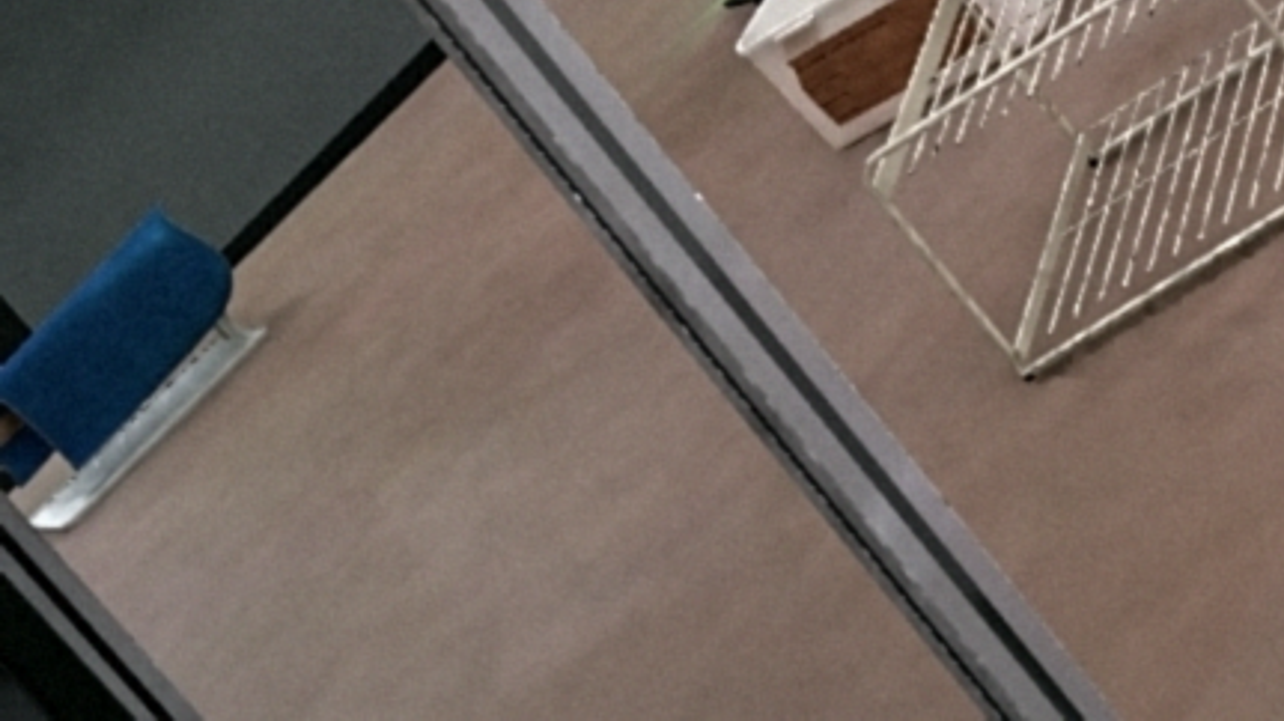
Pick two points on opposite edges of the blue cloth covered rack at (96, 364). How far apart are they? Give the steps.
Actual span ≈ 24.7 cm
Edges: (12, 473), (226, 259)
Span in the image = sqrt((226 - 12)^2 + (473 - 259)^2) = 303 px
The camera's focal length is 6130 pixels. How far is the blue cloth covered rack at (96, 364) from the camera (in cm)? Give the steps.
Distance from the camera = focal length * actual span / span in the image = 6130 * 24.7 / 303 = 499.7 cm
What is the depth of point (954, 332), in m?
3.894
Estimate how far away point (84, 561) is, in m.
4.857
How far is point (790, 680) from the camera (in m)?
3.569
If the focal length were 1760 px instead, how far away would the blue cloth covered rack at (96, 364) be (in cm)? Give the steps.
Distance from the camera = focal length * actual span / span in the image = 1760 * 24.7 / 303 = 143.5 cm
